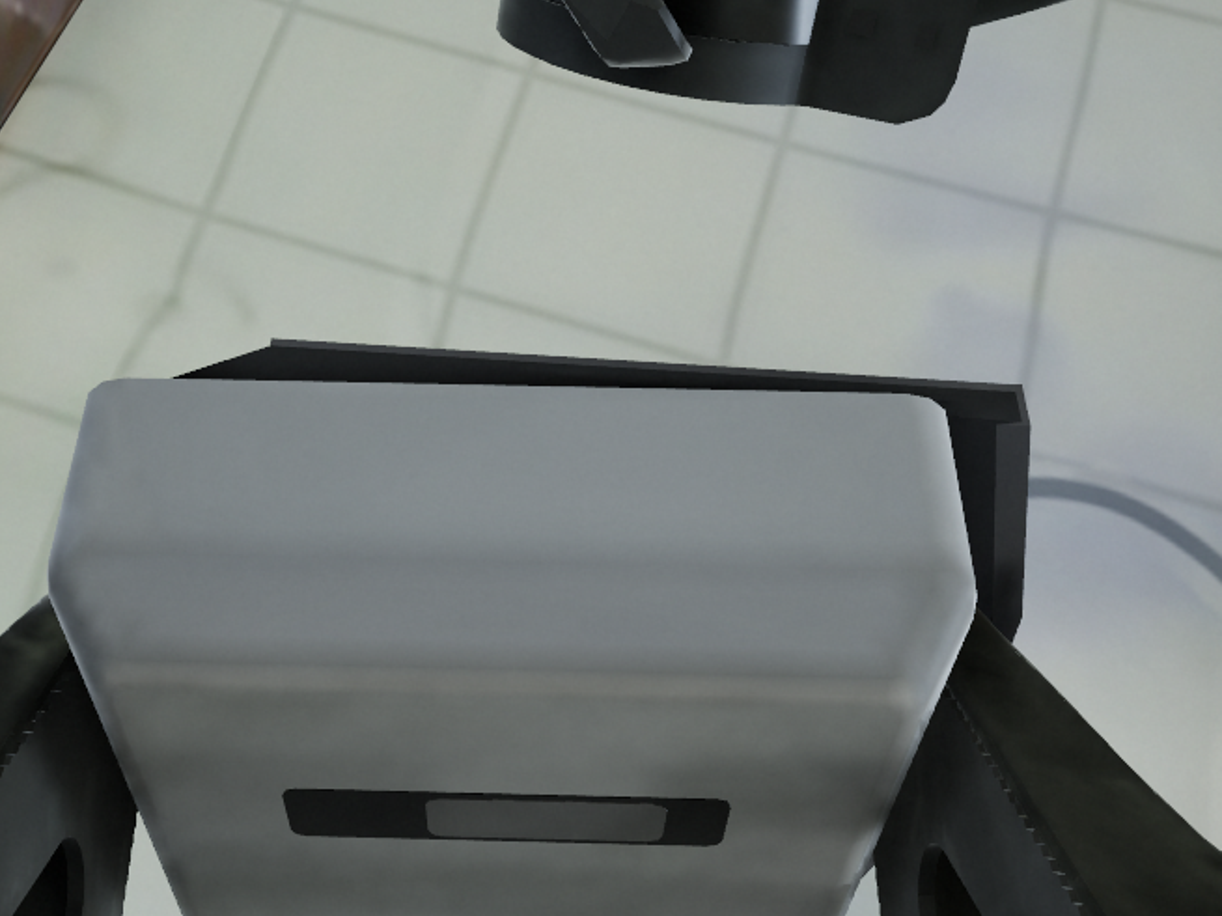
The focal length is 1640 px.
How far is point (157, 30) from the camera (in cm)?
45.0
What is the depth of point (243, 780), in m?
0.096
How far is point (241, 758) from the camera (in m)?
0.093
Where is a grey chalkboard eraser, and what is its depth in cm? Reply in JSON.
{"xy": [435, 735], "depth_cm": 9.1}
